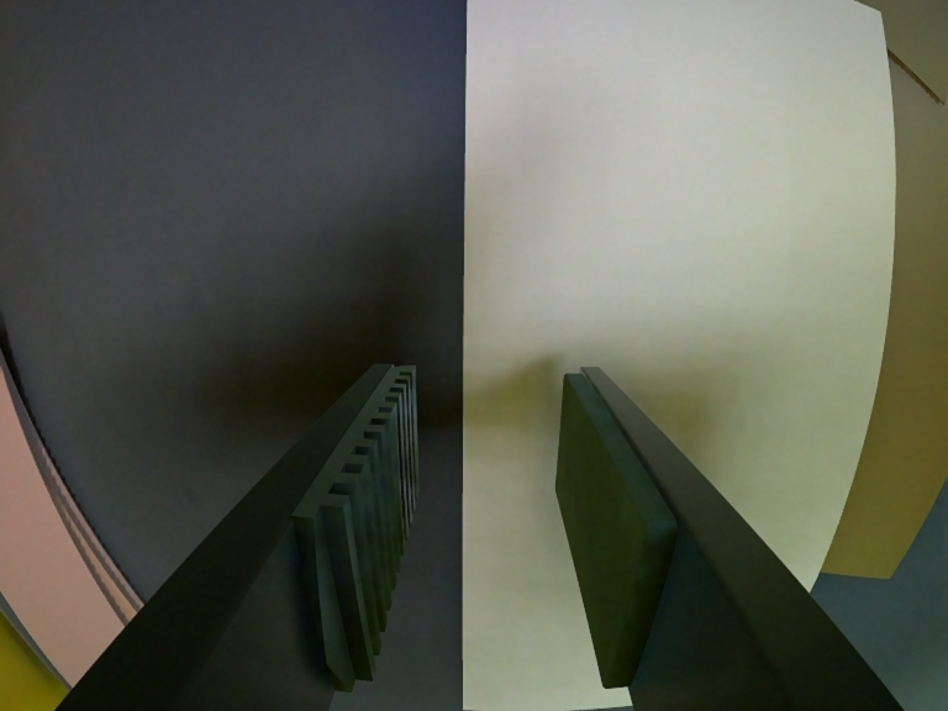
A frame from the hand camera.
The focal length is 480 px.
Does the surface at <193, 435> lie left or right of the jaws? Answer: left
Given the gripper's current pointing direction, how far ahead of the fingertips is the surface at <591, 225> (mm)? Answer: 20 mm
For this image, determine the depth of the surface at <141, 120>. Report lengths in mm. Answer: 91 mm
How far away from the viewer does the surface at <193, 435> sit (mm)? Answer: 110 mm
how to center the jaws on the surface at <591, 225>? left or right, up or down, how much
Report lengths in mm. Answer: 21 mm to the right; 36 mm up
